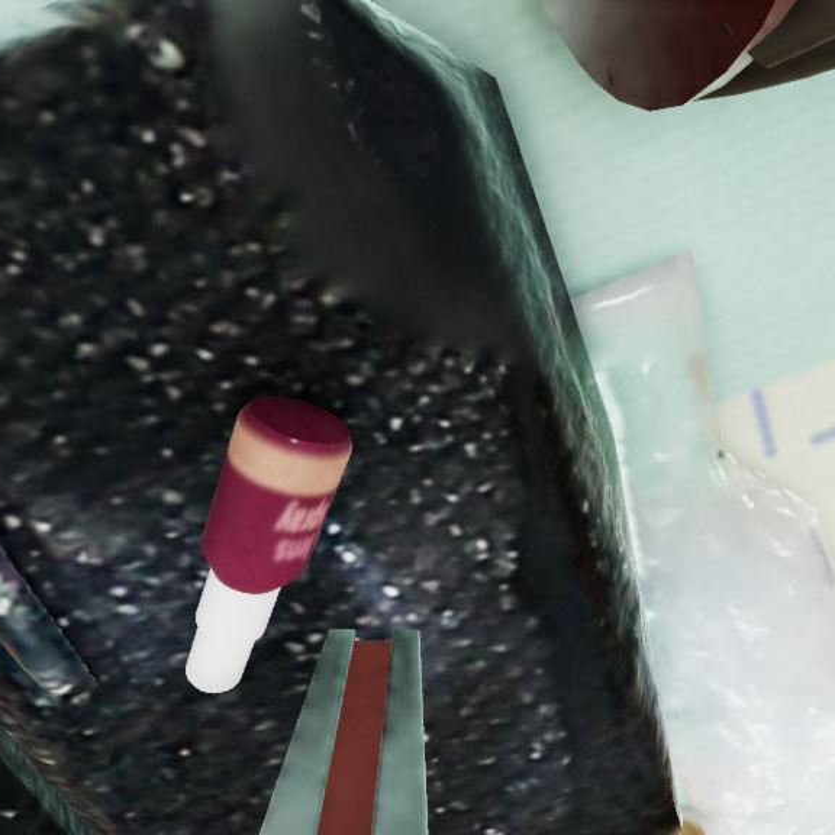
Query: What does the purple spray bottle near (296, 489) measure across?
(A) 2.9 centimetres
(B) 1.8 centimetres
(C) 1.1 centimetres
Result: (A) 2.9 centimetres
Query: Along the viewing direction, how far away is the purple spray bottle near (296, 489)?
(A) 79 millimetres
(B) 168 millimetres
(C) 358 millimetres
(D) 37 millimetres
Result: (B) 168 millimetres
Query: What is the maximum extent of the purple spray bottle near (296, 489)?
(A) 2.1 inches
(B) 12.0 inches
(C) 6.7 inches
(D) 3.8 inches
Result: (A) 2.1 inches
